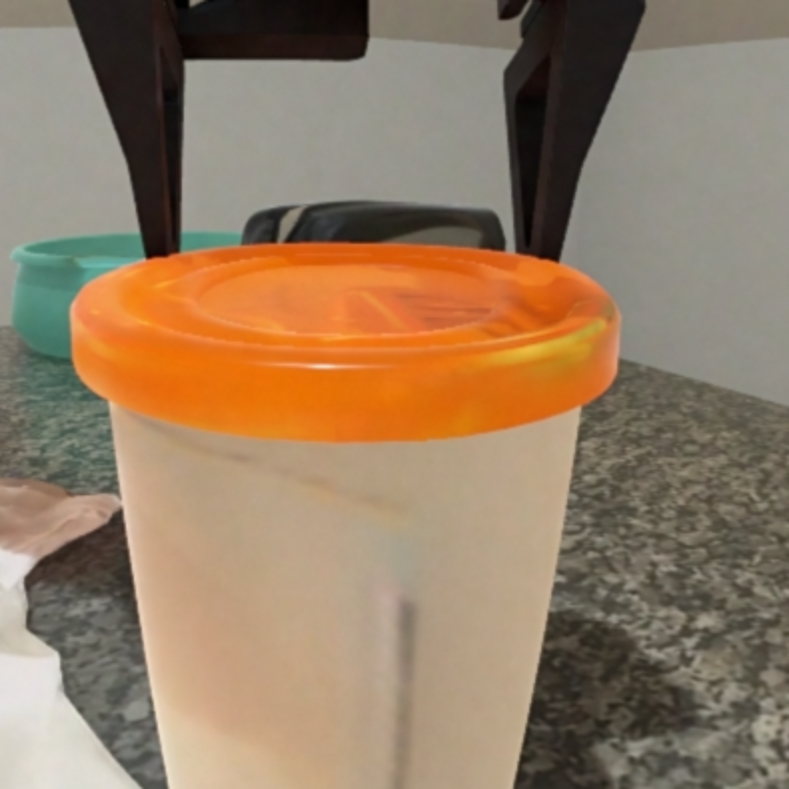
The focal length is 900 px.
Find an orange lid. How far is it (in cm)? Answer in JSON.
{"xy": [248, 320], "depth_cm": 14.6}
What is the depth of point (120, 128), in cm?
19.2
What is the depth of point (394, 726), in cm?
12.6
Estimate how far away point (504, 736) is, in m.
0.142
